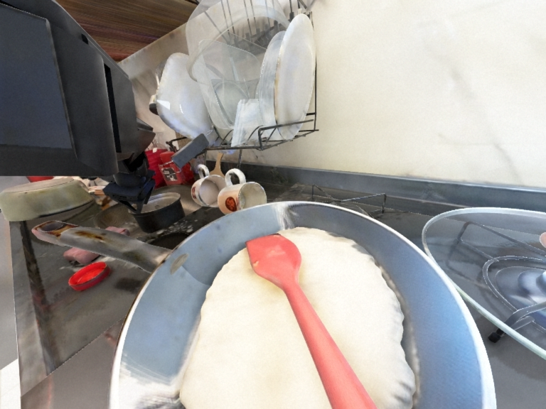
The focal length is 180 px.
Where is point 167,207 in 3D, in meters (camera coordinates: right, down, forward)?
(-0.312, 0.009, 0.523)

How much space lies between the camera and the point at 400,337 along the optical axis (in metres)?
0.129

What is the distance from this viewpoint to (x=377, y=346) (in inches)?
4.92

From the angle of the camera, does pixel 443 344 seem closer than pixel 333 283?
Yes

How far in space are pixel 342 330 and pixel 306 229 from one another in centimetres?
12.9

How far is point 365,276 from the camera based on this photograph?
0.174 m

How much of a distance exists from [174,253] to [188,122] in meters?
0.366

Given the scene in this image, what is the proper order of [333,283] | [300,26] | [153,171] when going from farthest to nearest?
[153,171] > [300,26] > [333,283]

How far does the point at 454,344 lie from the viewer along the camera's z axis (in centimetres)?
10.7

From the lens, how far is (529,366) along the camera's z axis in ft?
0.511

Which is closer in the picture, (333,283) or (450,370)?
(450,370)

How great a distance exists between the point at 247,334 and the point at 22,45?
215 mm

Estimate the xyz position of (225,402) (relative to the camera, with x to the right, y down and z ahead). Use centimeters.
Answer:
(-2.9, 12.1, 10.9)

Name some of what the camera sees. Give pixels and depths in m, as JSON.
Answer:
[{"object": "wire dish rack", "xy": [221, 148], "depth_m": 0.390}, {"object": "plate", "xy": [293, 73], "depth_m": 0.320}, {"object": "red spatula", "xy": [286, 255], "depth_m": 0.190}]

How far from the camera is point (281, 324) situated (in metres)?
0.144

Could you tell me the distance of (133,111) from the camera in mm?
224

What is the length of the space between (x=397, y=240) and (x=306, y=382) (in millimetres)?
146

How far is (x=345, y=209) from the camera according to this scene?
23.1 centimetres
